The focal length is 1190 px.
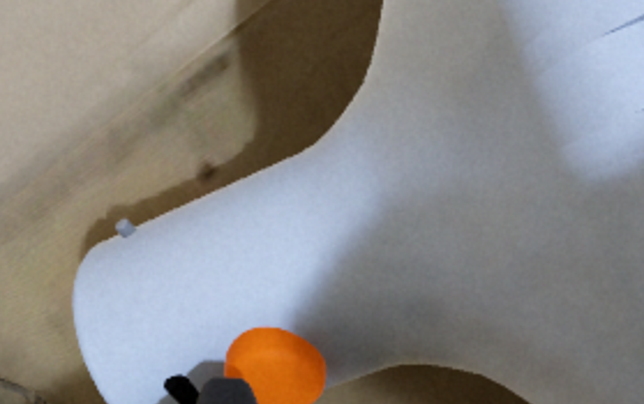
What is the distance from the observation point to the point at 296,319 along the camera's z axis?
0.137 m

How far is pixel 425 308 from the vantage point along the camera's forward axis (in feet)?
0.422

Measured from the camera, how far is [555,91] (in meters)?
0.082

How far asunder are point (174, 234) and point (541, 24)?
0.242ft

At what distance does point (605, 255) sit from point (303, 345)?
6.0cm

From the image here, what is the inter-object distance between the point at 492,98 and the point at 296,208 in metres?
0.047

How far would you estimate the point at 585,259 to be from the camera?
8.8cm

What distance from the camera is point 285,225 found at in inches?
5.42

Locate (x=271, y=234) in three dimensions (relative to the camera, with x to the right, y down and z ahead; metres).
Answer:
(-0.006, 0.004, 0.138)

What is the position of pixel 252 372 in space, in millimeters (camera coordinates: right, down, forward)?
(-8, 20, 137)

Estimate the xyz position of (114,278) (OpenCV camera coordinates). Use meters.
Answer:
(-0.026, 0.009, 0.147)

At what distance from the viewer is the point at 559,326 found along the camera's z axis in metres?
0.101

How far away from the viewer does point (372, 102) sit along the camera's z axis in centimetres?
13.0

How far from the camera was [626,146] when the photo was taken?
7.8 centimetres

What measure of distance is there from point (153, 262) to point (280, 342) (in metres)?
0.020

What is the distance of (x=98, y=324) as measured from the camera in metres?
0.145
